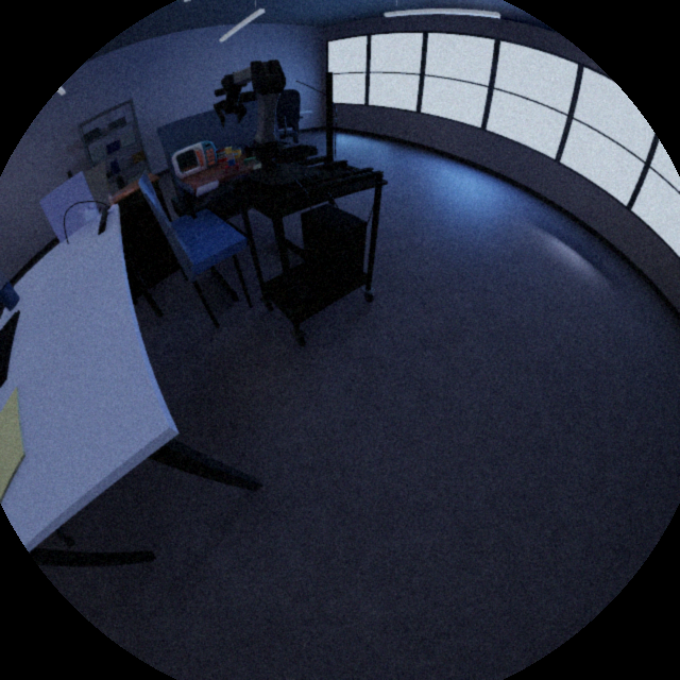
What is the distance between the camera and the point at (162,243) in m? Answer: 1.372m
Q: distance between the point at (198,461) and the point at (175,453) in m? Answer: 0.083m
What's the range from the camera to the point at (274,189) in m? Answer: 0.798m
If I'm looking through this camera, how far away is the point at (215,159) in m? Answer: 0.989m
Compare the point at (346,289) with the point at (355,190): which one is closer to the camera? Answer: the point at (355,190)
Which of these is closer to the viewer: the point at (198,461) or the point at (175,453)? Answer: the point at (175,453)
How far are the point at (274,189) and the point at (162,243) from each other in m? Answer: 1.121m
